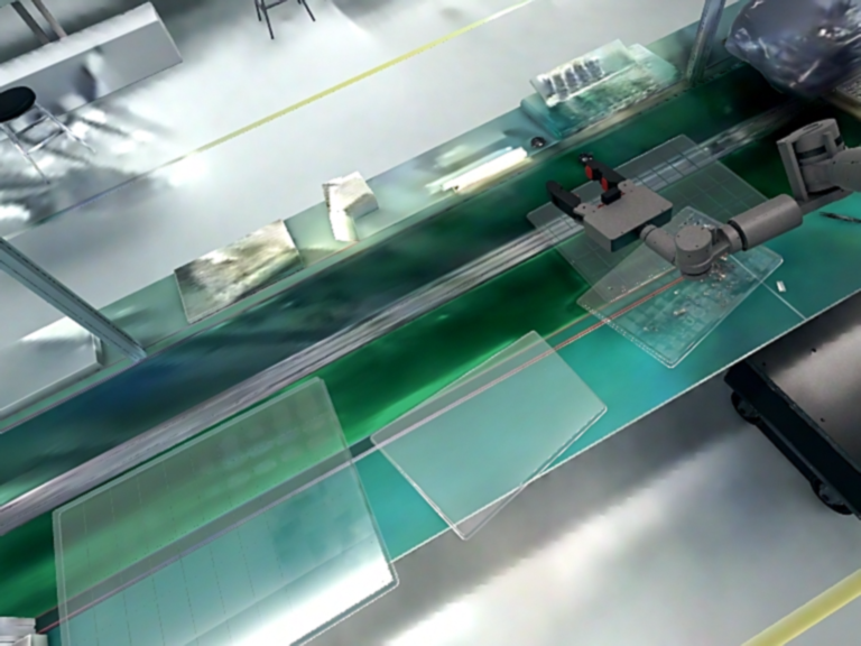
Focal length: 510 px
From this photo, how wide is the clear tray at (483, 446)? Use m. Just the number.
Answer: 0.29
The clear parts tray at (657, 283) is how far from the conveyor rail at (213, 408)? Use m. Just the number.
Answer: 1.20
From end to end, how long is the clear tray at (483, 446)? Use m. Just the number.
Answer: 0.46
